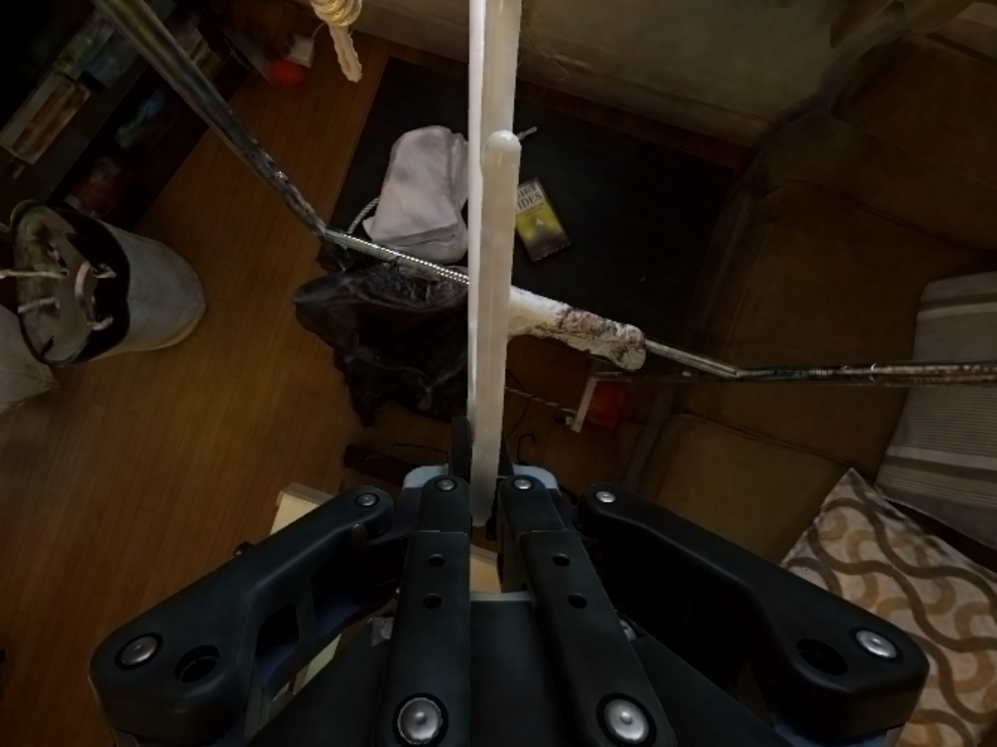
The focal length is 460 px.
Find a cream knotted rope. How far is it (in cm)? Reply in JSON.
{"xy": [331, 8], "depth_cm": 18.7}
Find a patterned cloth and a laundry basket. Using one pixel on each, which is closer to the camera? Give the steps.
Patterned cloth: at (616, 338), depth ~ 70.9 cm
Laundry basket: at (97, 308), depth ~ 120.5 cm
Compare the depths: 70.9 < 120.5
Answer: patterned cloth
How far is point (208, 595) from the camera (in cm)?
8.0
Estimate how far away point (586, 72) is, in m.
1.48
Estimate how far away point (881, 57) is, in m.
0.93
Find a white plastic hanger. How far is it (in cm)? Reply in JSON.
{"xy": [494, 129], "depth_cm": 9.5}
